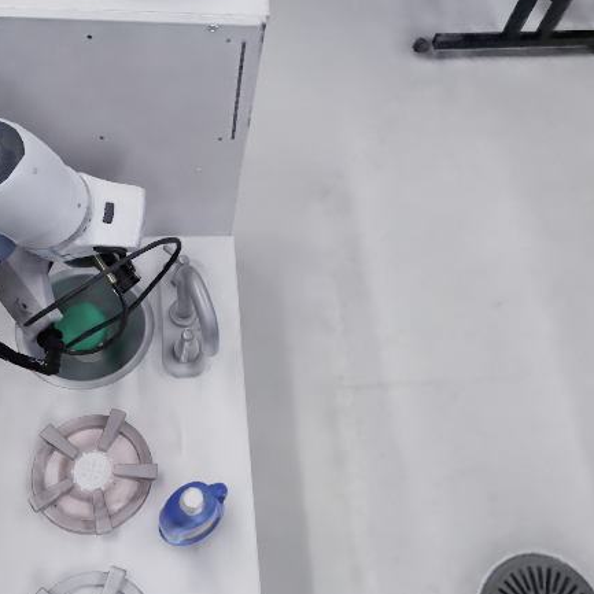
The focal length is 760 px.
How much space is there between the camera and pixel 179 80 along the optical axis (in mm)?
747

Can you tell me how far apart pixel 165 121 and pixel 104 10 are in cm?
15.0

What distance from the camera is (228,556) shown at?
2.793ft

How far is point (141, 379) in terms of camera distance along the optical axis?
3.029 feet

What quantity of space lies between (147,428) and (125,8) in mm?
468

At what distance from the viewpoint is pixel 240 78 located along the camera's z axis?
754 millimetres

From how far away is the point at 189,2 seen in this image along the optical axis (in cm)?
69.2

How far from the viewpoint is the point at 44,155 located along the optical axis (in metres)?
0.633

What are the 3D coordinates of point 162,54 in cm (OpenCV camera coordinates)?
(-12.7, -22.9, 71.3)

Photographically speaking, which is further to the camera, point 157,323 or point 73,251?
point 157,323

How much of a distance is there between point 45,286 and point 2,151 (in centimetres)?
19.0

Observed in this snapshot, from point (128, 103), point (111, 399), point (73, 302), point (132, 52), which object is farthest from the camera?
point (73, 302)

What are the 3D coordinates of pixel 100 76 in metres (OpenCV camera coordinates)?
(-0.190, -0.214, 0.731)

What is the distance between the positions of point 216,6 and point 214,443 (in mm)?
487

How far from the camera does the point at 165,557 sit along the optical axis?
2.758ft

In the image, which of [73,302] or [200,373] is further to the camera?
[73,302]

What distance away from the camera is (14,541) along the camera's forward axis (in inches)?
32.47

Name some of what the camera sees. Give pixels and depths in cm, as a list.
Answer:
- faucet spout [192,284]: 80.8 cm
- blue bottle [176,527]: 77.5 cm
